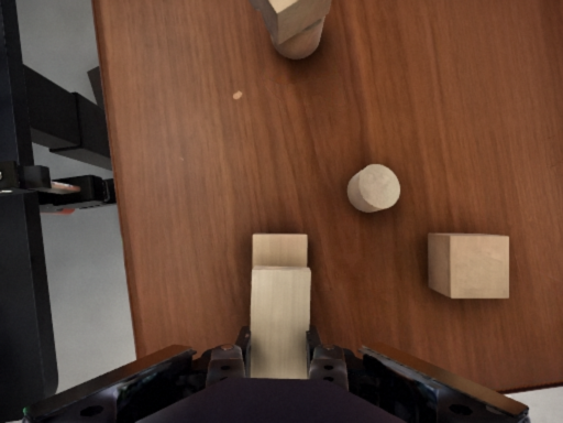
**Question:** What is the Euclidean distance between the surface at x=261, y=308 and the surface at x=79, y=397?
**Answer:** 9.0 centimeters

**Question:** Report the depth value at the wooden cylinder at x=298, y=47.
**Answer:** 19.9 centimeters

**Question:** Please tell me whether the surface at x=429, y=414 or the surface at x=261, y=308 is farther from the camera.
**Answer:** the surface at x=261, y=308

**Question:** From the camera, how far is the surface at x=459, y=248?
**Answer:** 18.1 centimeters

**Question:** Find the depth of the surface at x=35, y=364.
**Answer:** 25.6 centimeters

**Question:** Along the viewing direction, how far away is the surface at x=19, y=361?
**Answer:** 25.6 centimeters

**Question:** Looking at this photo, what's the depth of the surface at x=79, y=397?
**Answer:** 10.4 centimeters

